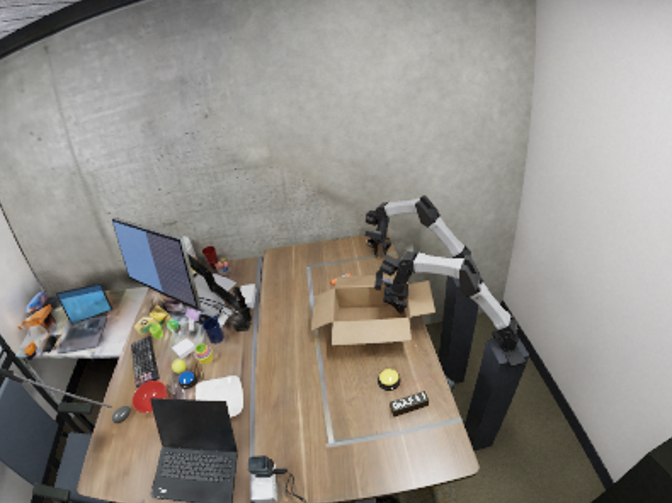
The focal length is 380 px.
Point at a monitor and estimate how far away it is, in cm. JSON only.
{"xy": [150, 257], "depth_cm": 168.3}
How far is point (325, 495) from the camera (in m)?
0.99
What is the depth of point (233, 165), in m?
1.91
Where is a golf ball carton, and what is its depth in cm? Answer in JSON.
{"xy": [415, 401], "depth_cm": 123.5}
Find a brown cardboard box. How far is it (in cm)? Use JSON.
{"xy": [341, 305], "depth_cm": 170.9}
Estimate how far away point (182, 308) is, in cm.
180.0
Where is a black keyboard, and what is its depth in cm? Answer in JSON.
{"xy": [143, 361], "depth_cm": 149.6}
